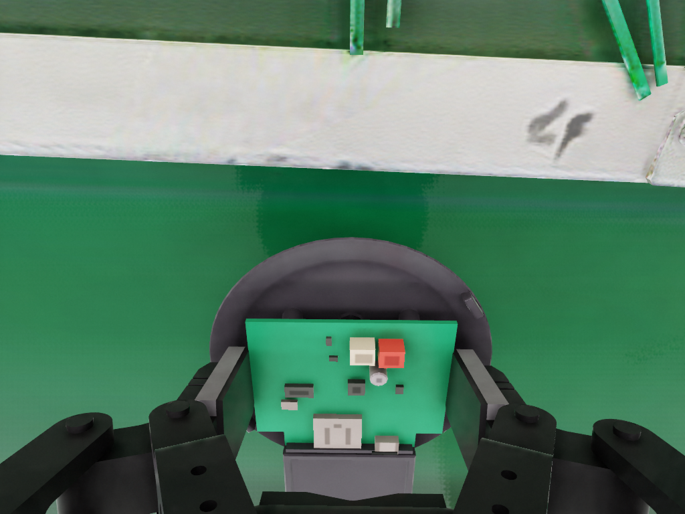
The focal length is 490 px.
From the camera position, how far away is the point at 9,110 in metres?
0.164

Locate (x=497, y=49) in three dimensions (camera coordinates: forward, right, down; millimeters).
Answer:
(163, 52, -69)

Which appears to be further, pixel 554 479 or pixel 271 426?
pixel 271 426

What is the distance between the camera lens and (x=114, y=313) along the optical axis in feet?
0.700

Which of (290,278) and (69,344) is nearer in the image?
(290,278)

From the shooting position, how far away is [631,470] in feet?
0.293

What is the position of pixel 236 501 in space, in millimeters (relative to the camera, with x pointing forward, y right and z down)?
(71, -15, 36)

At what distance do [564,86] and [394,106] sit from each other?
0.057 meters

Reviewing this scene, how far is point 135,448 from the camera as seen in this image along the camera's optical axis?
0.101 m

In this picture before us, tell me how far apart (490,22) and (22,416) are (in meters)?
0.269

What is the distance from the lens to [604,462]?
9.7cm

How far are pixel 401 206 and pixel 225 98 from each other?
0.077 meters

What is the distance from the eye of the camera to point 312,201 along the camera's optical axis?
191 millimetres

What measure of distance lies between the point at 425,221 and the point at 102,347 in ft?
0.507

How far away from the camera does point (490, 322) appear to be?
219 millimetres

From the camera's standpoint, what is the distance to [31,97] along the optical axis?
0.532 ft

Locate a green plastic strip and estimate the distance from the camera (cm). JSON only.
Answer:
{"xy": [622, 33], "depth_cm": 15.4}

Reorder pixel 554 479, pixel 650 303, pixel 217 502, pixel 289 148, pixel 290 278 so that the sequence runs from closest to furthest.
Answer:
pixel 217 502 < pixel 554 479 < pixel 290 278 < pixel 289 148 < pixel 650 303
